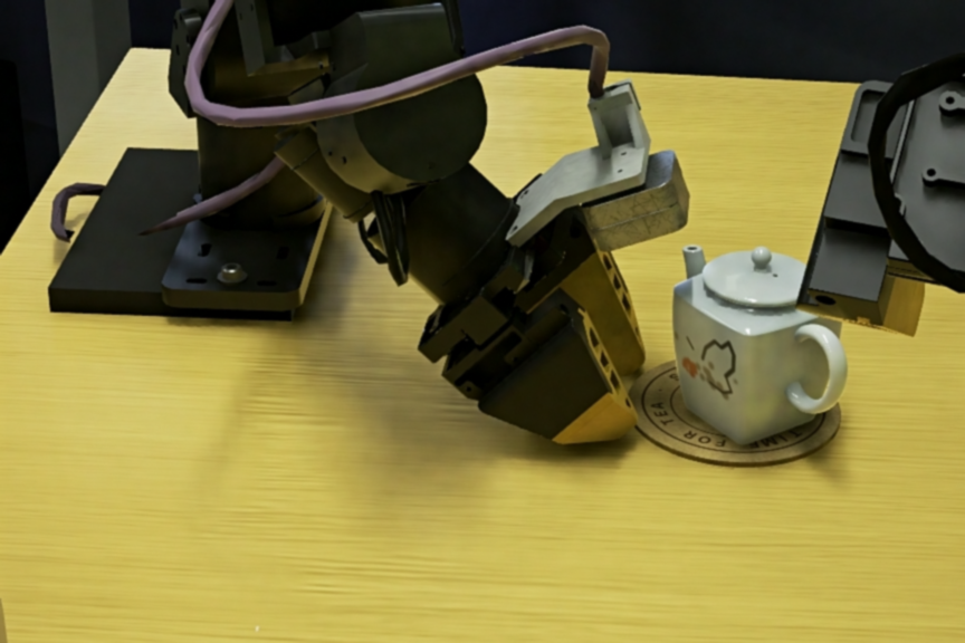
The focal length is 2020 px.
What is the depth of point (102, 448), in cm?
90.4
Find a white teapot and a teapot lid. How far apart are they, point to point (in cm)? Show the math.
White teapot: at (723, 384), depth ≈ 90.0 cm
Teapot lid: at (725, 277), depth ≈ 89.7 cm
Gap in the image plane ≈ 4.8 cm
Depth gap = 90.0 − 89.7 = 0.3 cm
Total distance = √(gap in the image plane² + depth gap²) = √(4.8² + 0.3²) = 4.8 cm
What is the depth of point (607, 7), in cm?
204.8
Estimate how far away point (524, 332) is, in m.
0.880
